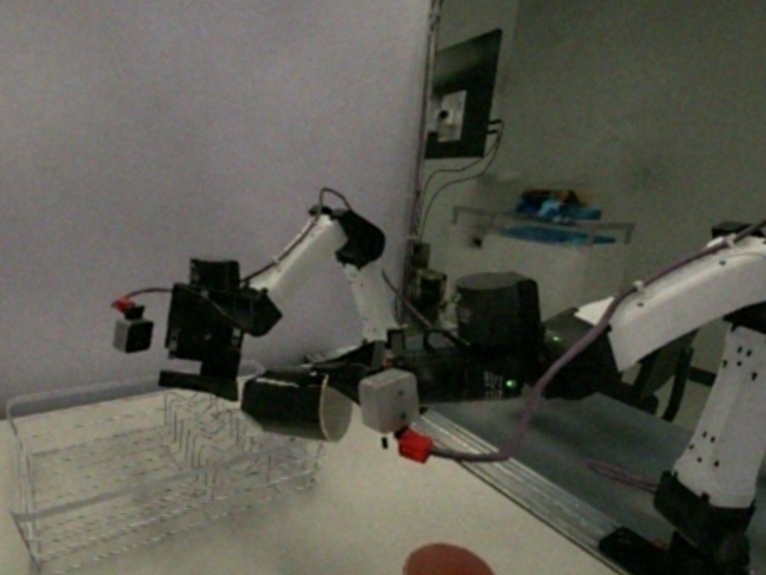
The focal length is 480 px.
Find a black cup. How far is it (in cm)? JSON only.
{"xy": [299, 407], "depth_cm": 50.6}
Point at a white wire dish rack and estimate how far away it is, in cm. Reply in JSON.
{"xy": [46, 511], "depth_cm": 51.0}
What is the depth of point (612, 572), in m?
0.634
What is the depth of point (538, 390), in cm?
37.5
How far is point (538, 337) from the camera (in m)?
0.437
